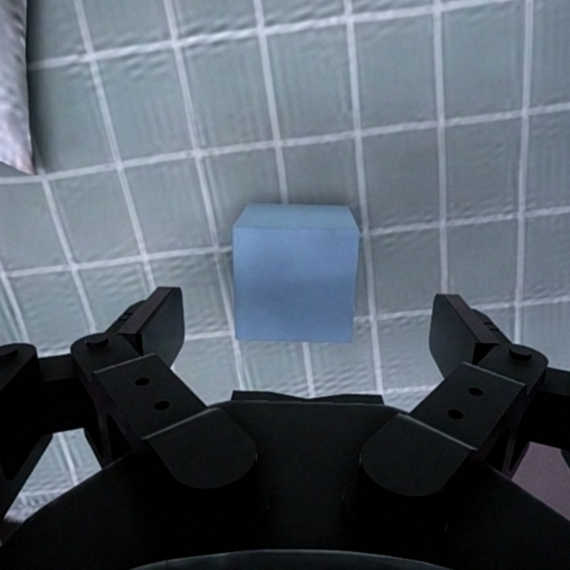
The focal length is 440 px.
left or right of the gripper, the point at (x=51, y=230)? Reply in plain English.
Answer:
Measured against the claw, the point at (x=51, y=230) lies left.
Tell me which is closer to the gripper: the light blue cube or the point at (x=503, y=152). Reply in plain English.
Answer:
Of the two candidates, the light blue cube and the point at (x=503, y=152), the one nearest the TCP is the light blue cube.
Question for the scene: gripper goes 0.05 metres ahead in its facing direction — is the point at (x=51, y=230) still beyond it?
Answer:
yes
